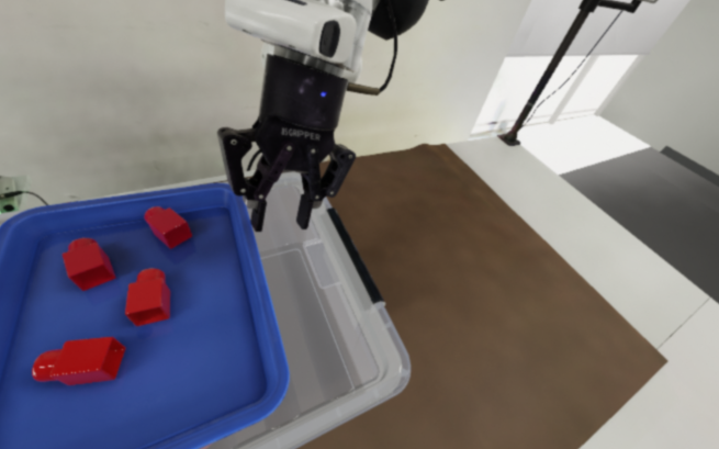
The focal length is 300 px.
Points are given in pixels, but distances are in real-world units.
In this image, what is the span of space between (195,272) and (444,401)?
43.1 cm

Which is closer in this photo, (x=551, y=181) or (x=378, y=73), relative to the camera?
(x=551, y=181)

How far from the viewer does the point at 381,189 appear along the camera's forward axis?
0.82 metres

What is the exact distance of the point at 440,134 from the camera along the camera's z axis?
189.0 cm

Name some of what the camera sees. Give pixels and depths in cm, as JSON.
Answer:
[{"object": "red block", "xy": [86, 268], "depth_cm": 34.5}, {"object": "clear plastic box", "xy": [378, 302], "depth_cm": 39.8}]

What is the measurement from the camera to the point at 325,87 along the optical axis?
256 mm

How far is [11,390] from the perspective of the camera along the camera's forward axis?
292 millimetres

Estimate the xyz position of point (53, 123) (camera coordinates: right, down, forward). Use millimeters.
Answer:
(-983, -328, 1016)

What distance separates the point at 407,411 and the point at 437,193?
0.56 metres

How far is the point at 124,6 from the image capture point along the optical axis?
2.908 feet

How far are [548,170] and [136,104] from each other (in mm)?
1462

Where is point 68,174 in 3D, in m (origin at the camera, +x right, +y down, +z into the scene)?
(-1.052, -0.185, 1.142)

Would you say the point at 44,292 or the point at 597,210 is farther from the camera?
the point at 597,210

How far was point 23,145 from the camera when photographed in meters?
1.03

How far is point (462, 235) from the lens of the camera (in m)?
0.74

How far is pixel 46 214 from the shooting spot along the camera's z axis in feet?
1.28

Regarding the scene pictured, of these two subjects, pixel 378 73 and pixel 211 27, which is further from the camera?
pixel 378 73

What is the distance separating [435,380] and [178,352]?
393 mm
